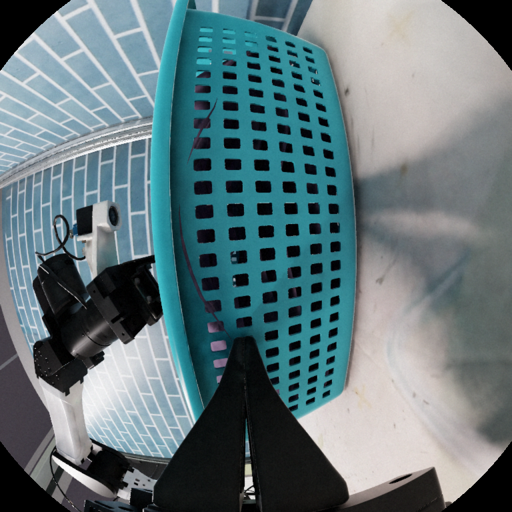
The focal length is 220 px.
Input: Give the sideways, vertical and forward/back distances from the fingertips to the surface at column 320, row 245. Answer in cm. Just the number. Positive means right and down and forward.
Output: [+4.2, -3.3, +3.6]
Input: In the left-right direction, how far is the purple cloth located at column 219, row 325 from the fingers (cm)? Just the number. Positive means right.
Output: -1.1
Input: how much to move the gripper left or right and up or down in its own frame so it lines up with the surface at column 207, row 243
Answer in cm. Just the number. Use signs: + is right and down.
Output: [-1.4, -4.4]
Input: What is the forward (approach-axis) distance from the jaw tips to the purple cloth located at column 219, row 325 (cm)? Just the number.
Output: 0.5
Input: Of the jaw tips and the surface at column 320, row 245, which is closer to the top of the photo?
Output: the surface at column 320, row 245
